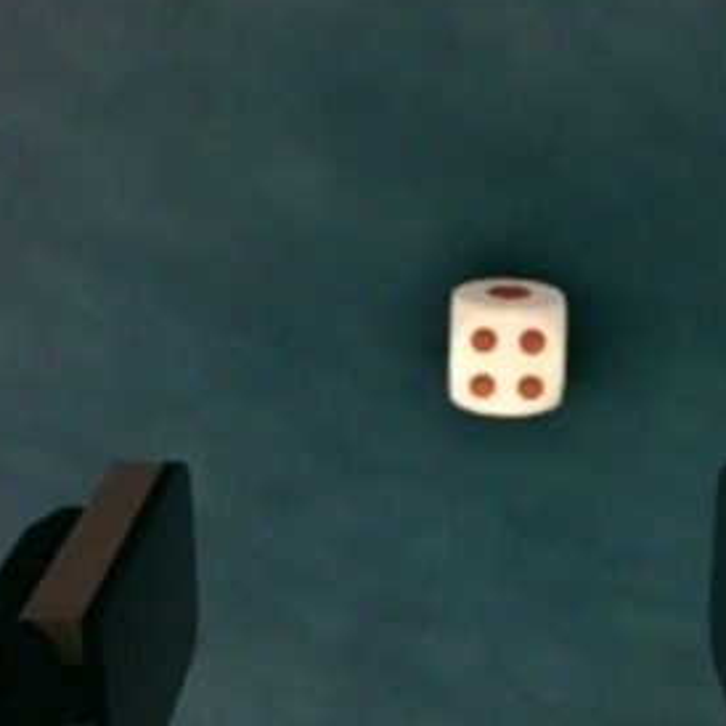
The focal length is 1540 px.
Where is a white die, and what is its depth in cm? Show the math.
Location: (488, 372)
Endpoints: (507, 278), (507, 415)
Size in pixels = 415 - 278 = 137 px
True size ≈ 2.2 cm
Distance = focal length · true size / size in pixels = 1540 · 2.2 / 137 = 24.7 cm
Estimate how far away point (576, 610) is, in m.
0.259
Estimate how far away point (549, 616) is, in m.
0.260
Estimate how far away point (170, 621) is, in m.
0.148
